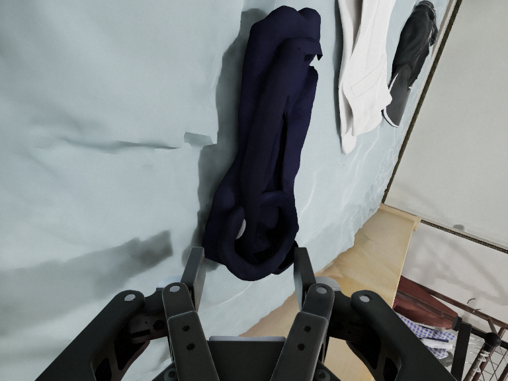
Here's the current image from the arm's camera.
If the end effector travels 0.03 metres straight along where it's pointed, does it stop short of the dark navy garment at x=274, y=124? yes
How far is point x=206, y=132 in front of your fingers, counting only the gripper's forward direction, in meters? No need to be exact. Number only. 0.05
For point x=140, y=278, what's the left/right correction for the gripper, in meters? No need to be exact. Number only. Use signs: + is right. -0.08
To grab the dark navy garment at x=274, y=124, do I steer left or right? right
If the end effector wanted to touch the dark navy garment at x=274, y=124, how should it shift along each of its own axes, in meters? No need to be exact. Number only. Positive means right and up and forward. [0.02, 0.07, 0.05]
